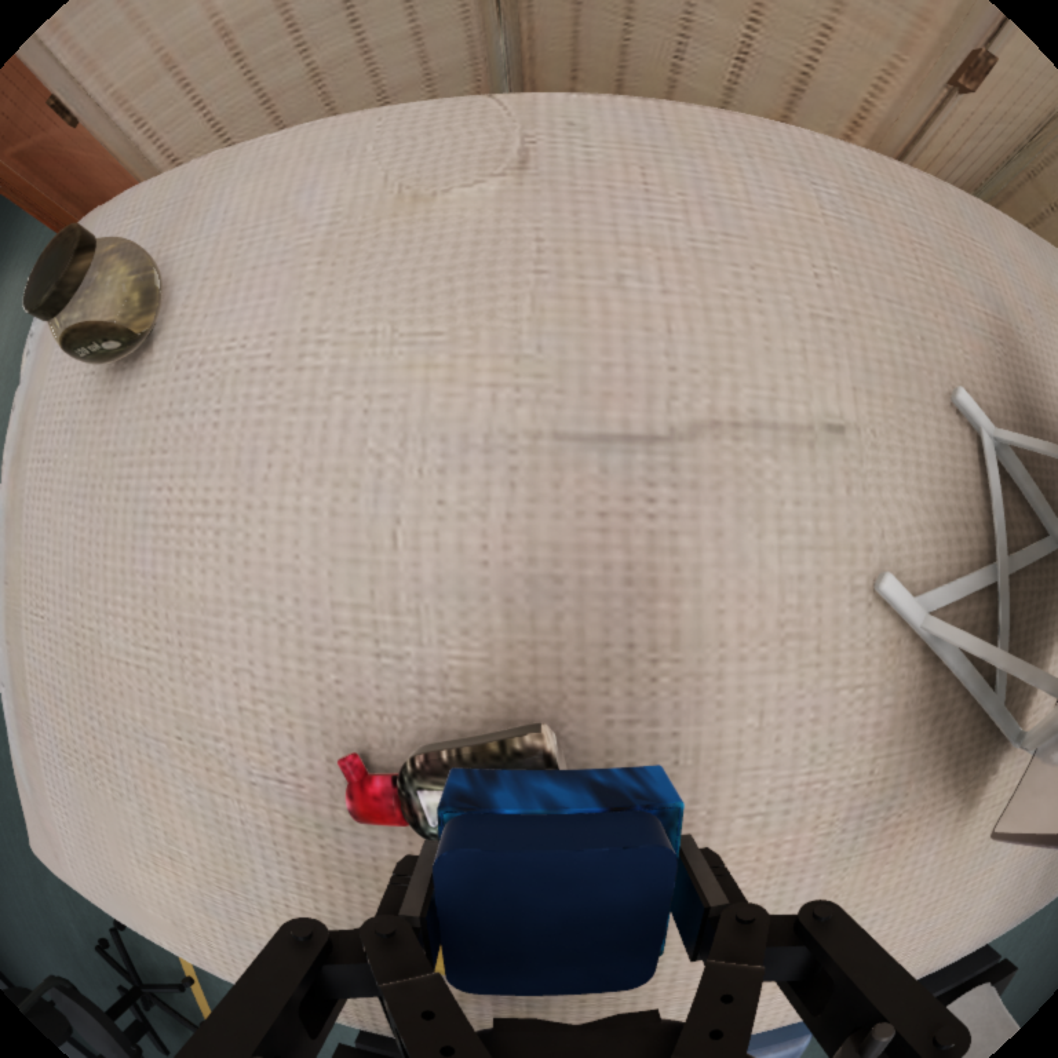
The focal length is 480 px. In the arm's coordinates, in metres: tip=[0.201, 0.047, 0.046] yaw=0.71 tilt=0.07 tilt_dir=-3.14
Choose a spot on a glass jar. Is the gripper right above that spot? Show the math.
Glass jar: pixel (95, 335)
Where the gripper would land: (557, 777)
Offset right in the picture ~ -0.285 m
Offset up in the picture ~ 0.229 m
Picture right, in the arm's axes = (cos(yaw), sin(yaw)) = (cos(0.71), sin(0.71)) = (0.758, 0.652)
Picture up, in the arm's axes = (-sin(yaw), cos(yaw)) = (-0.652, 0.758)
Move = offset right * picture right + offset up * picture up = -0.285 * (0.758, 0.652) + 0.229 * (-0.652, 0.758) = (-0.365, -0.012) m
Goal = tip + move = (0.201, 0.047) + (-0.365, -0.012) = (-0.164, 0.035) m
Distance to move = sqrt((-0.365)**2 + (-0.012)**2) = 0.365 m
Lined up (within 0.02 m)? 0.365 >= 0.02, so no
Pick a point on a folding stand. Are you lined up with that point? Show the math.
Folding stand: pixel (942, 637)
Where the gripper would land: (557, 777)
Offset right in the picture ~ 0.210 m
Offset up in the picture ~ 0.049 m
Picture right, in the arm's axes = (cos(yaw), sin(yaw)) = (cos(0.71), sin(0.71)) = (0.758, 0.652)
Picture up, in the arm's axes = (-sin(yaw), cos(yaw)) = (-0.652, 0.758)
Move = offset right * picture right + offset up * picture up = 0.210 * (0.758, 0.652) + 0.049 * (-0.652, 0.758) = (0.127, 0.174) m
Goal = tip + move = (0.201, 0.047) + (0.127, 0.174) = (0.328, 0.221) m
Distance to move = sqrt(0.127**2 + 0.174**2) = 0.215 m
Lined up (within 0.02 m)? 0.215 >= 0.02, so no
